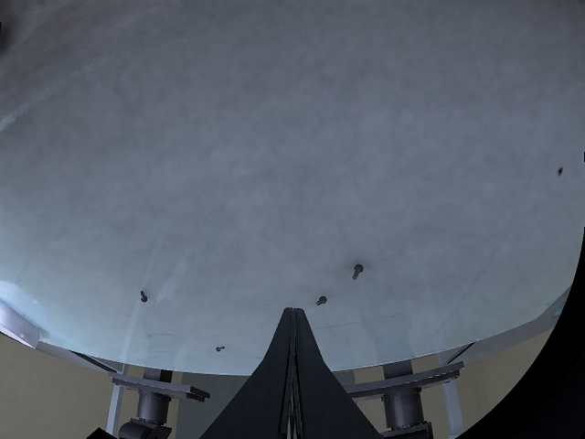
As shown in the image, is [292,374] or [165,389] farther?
[165,389]

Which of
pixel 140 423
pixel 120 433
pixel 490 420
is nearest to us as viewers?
pixel 490 420

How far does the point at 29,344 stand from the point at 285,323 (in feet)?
1.498

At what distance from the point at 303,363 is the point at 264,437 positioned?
2.9cm

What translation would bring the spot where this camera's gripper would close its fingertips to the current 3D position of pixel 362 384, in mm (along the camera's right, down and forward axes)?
(107, 211, 240)

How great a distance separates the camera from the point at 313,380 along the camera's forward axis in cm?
6.2

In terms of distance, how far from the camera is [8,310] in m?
0.213

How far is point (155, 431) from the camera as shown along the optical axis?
0.322m

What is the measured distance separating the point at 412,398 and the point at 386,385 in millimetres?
51

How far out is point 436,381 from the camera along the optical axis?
322 millimetres

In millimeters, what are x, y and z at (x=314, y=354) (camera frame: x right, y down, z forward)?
(7, 41, 74)

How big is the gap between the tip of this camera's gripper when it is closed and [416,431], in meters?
0.375

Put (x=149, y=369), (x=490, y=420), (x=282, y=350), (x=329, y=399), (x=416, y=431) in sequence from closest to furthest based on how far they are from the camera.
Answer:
1. (x=490, y=420)
2. (x=329, y=399)
3. (x=282, y=350)
4. (x=416, y=431)
5. (x=149, y=369)

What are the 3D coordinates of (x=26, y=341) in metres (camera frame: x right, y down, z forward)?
(-0.406, 0.186, 0.228)

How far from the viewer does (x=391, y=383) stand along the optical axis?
1.100ft

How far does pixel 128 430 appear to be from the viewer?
308 mm

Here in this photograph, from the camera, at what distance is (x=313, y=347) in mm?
77

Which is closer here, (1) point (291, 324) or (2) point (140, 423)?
(1) point (291, 324)

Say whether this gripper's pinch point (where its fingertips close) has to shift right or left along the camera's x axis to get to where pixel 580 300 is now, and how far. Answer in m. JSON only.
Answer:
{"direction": "right", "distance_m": 0.017}

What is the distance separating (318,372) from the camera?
0.213 ft

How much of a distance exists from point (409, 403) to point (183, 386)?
14.76 inches

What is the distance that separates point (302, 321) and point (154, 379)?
0.495 meters

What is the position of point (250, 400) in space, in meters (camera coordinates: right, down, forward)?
(-0.010, 0.044, 0.054)

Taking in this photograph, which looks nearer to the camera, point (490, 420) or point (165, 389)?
point (490, 420)

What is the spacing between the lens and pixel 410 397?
1.047 feet

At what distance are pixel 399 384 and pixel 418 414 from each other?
0.061 metres

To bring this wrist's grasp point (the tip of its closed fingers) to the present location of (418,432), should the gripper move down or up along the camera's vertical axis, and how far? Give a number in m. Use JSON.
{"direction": "down", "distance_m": 0.271}
